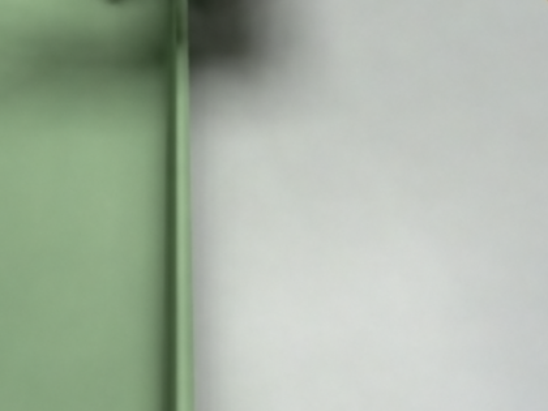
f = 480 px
How far into the scene is the surface at (345, 198), counting from the camera?
A) 15.4 centimeters B) 7.2 centimeters
Answer: A
Is the camera more than 10 centimeters away from the surface at (15, 154)?
A) Yes B) No
Answer: A
Along the viewing direction, how far away is the surface at (226, 342)?
A) 13.6 centimeters B) 23.0 centimeters C) 8.0 centimeters
Answer: A
Which is farther out, the surface at (390, 50) or the surface at (172, 128)?
A) the surface at (390, 50) B) the surface at (172, 128)
Answer: A
dist the surface at (15, 154) to the surface at (390, 50)?
A) 6.7 centimeters B) 13.1 centimeters C) 25.5 centimeters
Answer: B
Check: the surface at (346, 33) nearer than 7 centimeters to camera?
A) Yes B) No
Answer: B
Estimate the camera's range to the surface at (459, 230).
A) 11.0 centimeters B) 15.6 centimeters
Answer: B
